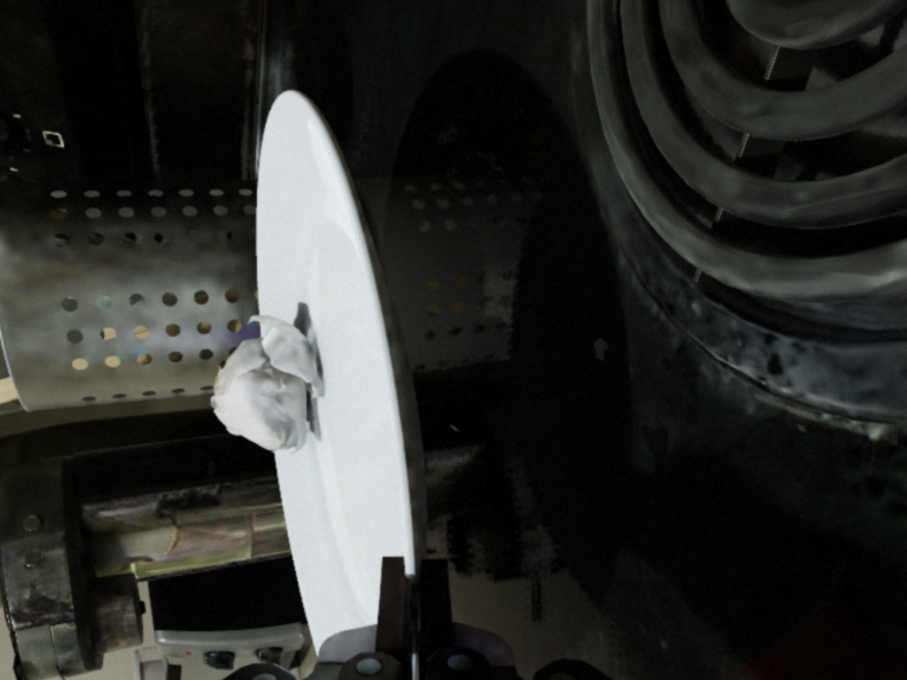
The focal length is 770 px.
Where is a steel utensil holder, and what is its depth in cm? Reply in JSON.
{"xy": [25, 231], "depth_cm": 35.8}
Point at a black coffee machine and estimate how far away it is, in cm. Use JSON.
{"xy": [58, 616], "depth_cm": 64.2}
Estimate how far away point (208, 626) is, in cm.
94.5
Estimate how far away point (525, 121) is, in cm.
23.6
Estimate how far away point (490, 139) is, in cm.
26.1
